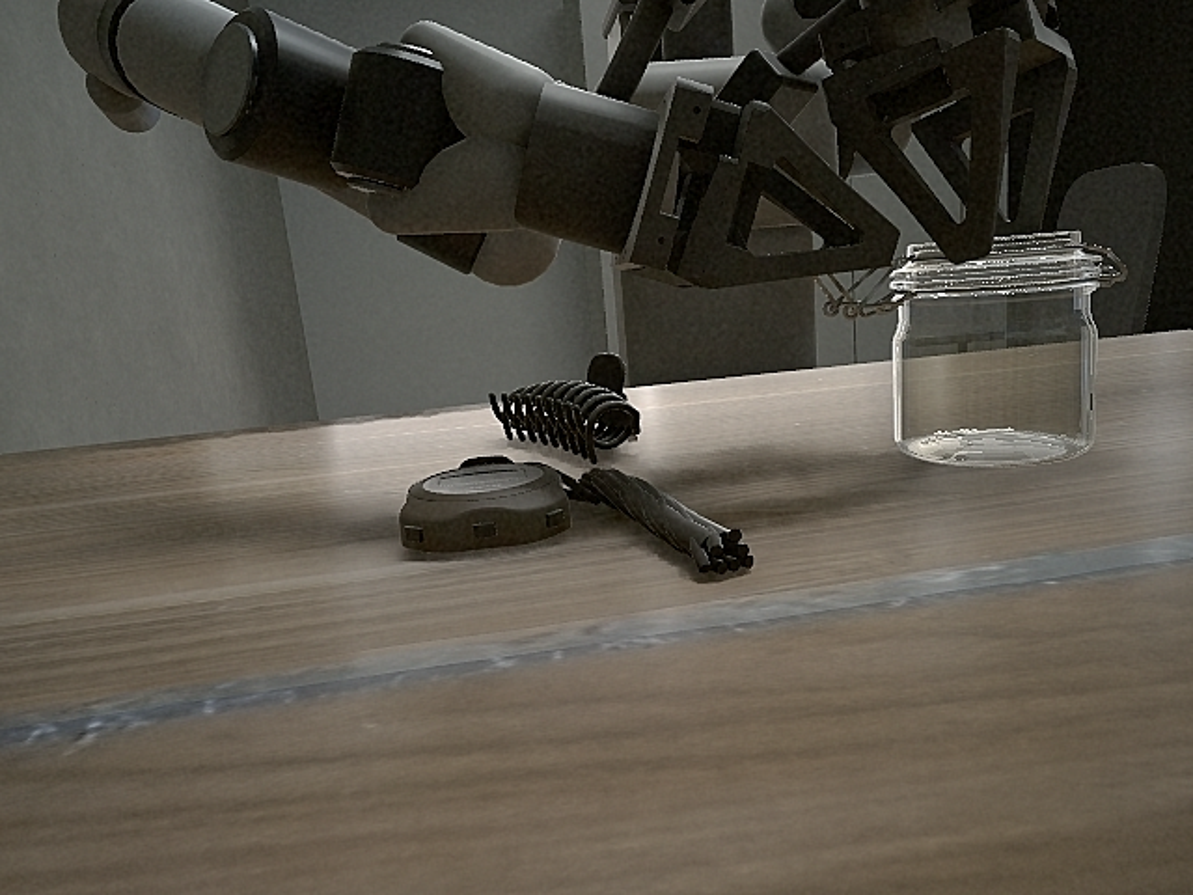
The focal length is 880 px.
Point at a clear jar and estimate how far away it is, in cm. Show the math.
Pixel: (1009, 366)
Opposite edges: (969, 261), (986, 466)
Apparent size = √((986 - 969)² + (466 - 261)²) = 206 px
Real size ≈ 8.0 cm
Depth = focal length · real size / apparent size = 880 · 8.0 / 206 = 34.2 cm
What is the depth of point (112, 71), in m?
0.478
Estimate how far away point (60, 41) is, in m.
1.505
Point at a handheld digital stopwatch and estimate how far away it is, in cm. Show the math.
Pixel: (435, 509)
Opposite edges: (399, 516), (566, 497)
Apparent size = √((566 - 399)² + (516 - 497)²) = 168 px
Real size ≈ 5.8 cm
Depth = focal length · real size / apparent size = 880 · 5.8 / 168 = 30.4 cm
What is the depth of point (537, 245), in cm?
64.4
